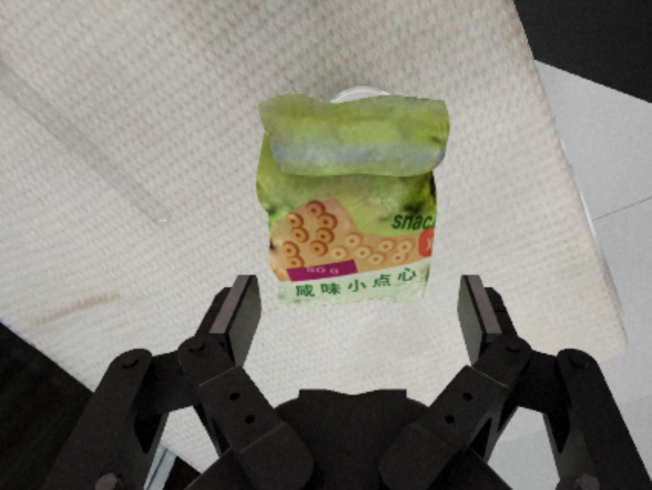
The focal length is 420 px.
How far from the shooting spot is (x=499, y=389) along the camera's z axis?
10.9cm

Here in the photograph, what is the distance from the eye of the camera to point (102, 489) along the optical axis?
0.102 m

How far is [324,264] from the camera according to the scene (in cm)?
22.1

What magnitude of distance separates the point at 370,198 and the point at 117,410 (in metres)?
0.128

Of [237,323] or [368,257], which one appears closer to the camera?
[237,323]

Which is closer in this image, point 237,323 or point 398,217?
point 237,323

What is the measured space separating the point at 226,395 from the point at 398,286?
0.139 meters

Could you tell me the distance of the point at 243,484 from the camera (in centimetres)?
10.1

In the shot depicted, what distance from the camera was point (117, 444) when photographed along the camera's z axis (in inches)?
4.48

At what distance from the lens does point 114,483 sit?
10.4 cm

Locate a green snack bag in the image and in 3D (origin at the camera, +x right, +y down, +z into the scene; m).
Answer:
(338, 249), at (0.008, 0.002, 0.214)

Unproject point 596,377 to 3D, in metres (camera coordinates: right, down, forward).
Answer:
(0.079, 0.038, 0.115)

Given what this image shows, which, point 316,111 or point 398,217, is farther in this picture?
point 398,217

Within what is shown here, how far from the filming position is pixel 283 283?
0.776ft

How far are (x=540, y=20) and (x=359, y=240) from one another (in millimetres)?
581

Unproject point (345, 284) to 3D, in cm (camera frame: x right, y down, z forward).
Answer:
(1.2, 2.2, 23.1)

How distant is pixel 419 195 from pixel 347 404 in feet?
0.383

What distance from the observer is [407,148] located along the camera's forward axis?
0.181m
